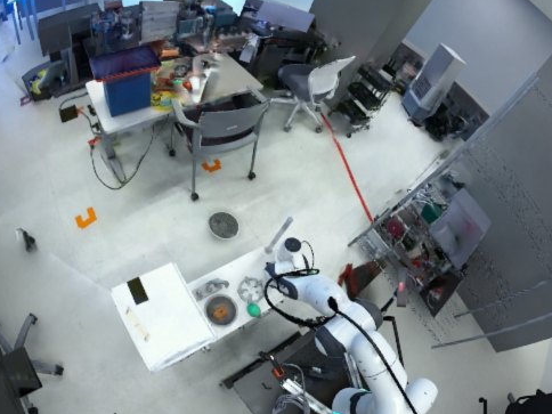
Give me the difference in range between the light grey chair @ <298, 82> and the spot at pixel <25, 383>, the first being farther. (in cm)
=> ~178 cm
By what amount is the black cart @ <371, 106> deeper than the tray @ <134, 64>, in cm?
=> ~120 cm
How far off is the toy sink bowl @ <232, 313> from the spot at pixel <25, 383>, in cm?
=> ~111 cm
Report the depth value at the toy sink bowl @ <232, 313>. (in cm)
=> ~127 cm
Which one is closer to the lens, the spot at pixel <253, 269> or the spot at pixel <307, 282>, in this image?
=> The spot at pixel <307, 282>
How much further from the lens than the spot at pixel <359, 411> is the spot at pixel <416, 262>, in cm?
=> ~116 cm
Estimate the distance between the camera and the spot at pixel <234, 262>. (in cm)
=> ~137 cm
